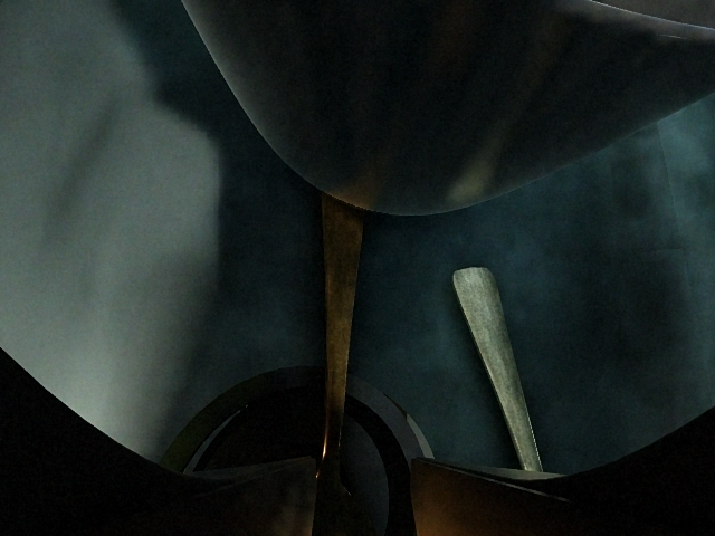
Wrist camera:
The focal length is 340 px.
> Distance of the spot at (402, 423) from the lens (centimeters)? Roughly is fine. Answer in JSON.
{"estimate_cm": 12}
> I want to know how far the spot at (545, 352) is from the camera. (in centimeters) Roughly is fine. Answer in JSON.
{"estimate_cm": 15}
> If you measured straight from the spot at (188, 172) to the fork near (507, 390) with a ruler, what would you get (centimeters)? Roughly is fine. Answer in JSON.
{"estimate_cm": 14}
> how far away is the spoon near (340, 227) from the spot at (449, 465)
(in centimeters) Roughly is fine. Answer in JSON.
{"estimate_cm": 8}
